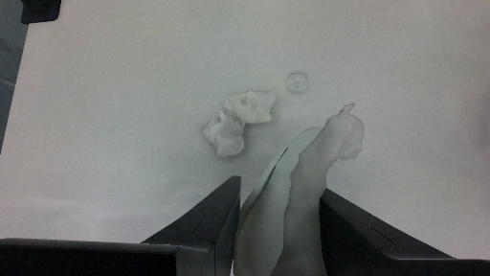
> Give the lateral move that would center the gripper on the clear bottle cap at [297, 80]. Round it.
Roughly 6 cm to the right.
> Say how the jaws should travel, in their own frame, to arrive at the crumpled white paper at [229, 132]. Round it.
It's 3 cm to the left, 5 cm down and 22 cm forward in the gripper's frame.
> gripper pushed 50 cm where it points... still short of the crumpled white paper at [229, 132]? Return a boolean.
false
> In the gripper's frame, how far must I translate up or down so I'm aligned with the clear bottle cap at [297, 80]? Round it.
The TCP, moving up or down in gripper coordinates to center on the clear bottle cap at [297, 80], needs to go 2 cm up.
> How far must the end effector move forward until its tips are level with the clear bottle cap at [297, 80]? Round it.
Close to 26 cm.
